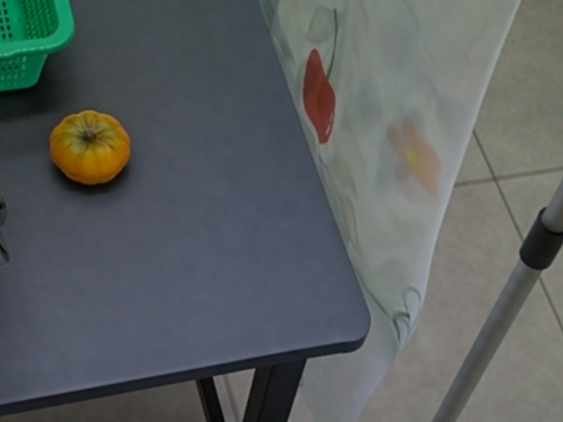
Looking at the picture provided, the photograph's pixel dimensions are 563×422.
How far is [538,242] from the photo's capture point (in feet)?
3.185

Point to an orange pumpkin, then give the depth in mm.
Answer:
(91,137), 1231 mm

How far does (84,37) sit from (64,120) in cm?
16.1

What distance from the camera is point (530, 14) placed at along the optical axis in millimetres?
2575

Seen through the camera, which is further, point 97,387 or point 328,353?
point 328,353

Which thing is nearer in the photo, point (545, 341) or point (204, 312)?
point (204, 312)

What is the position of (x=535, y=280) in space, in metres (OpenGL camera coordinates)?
(0.211, -0.058, -1.019)

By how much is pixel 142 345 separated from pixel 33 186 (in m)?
0.213

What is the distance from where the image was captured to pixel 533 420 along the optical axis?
202.2cm

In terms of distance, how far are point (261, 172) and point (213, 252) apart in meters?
0.116

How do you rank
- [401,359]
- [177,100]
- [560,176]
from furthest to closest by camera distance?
1. [560,176]
2. [401,359]
3. [177,100]

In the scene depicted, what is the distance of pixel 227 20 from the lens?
142.3cm

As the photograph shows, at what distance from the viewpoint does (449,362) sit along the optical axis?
2065 millimetres

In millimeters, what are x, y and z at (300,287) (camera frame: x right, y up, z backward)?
(19, -77, -1227)

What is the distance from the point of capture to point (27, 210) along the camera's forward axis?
1237mm

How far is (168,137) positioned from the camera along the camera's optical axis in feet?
4.312

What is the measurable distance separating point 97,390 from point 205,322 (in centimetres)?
12.4

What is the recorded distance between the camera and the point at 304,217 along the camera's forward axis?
1277mm
